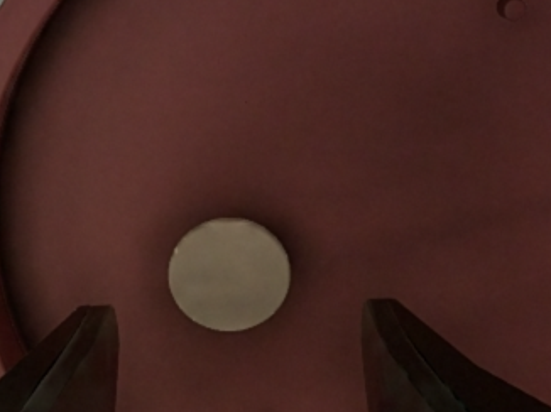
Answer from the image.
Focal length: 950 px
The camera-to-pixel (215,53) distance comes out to 15.5 cm.
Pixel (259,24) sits 15.4 cm from the camera.
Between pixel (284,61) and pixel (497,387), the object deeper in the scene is pixel (284,61).
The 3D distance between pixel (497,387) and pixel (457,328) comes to 7.1 cm.
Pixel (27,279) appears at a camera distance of 16.8 cm.
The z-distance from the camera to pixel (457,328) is 17.5 cm.
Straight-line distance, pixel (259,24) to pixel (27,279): 6.1 cm.
